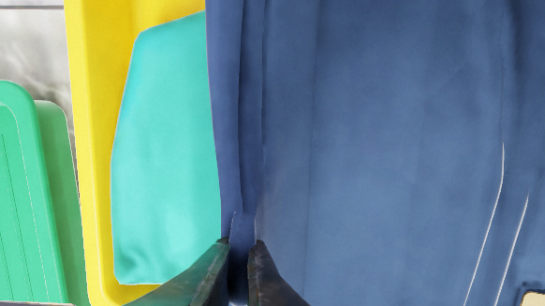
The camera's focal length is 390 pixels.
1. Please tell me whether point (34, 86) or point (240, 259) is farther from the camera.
point (34, 86)
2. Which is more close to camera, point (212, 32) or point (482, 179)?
point (212, 32)
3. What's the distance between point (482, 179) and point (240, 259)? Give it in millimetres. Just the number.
154
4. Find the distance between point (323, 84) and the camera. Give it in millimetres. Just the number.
194
